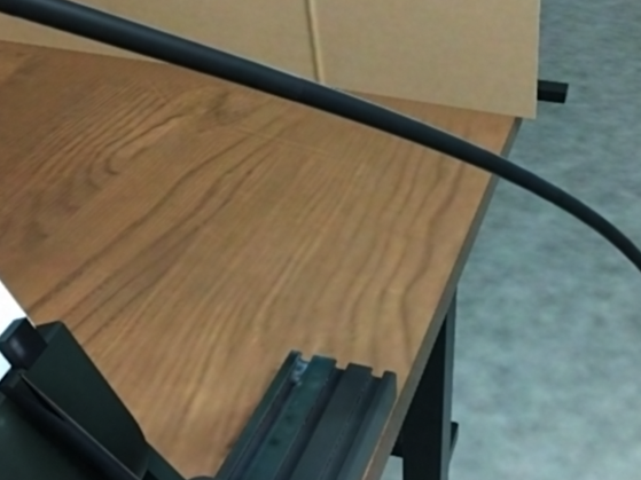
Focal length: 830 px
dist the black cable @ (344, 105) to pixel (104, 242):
40.9 cm
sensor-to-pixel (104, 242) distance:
58.0 cm
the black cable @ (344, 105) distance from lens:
20.1 cm
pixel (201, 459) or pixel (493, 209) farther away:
pixel (493, 209)
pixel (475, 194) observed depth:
60.5 cm
